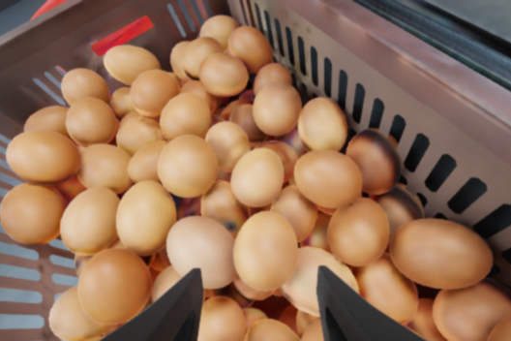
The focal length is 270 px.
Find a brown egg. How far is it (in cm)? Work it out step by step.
Location: (272, 247)
Edges: (265, 211), (265, 290)
Size in the image = 290 - 211 = 79 px
True size ≈ 4.6 cm
Depth = focal length * true size / size in the image = 270 * 4.6 / 79 = 15.7 cm
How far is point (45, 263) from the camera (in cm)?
22.8
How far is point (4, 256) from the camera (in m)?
0.199
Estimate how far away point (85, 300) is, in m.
0.164
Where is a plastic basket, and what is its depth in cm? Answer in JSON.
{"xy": [488, 117], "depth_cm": 11.8}
